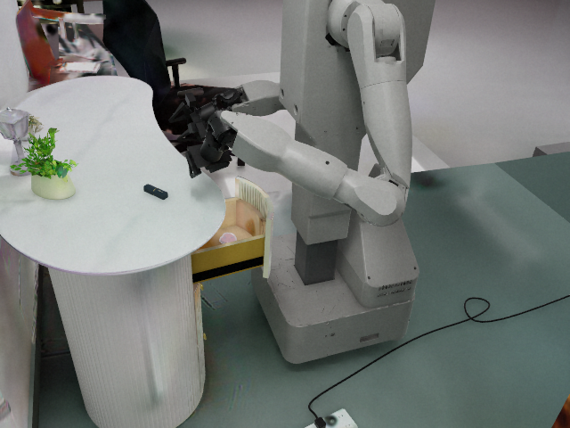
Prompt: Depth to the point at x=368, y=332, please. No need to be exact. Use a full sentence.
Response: The distance between the camera and the point at x=368, y=332 comes out to 2.0 m.

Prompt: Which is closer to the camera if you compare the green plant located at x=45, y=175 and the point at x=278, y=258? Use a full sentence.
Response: The nearer to the camera, of the green plant located at x=45, y=175 and the point at x=278, y=258, is the green plant located at x=45, y=175.

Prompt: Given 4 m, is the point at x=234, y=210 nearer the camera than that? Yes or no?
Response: Yes

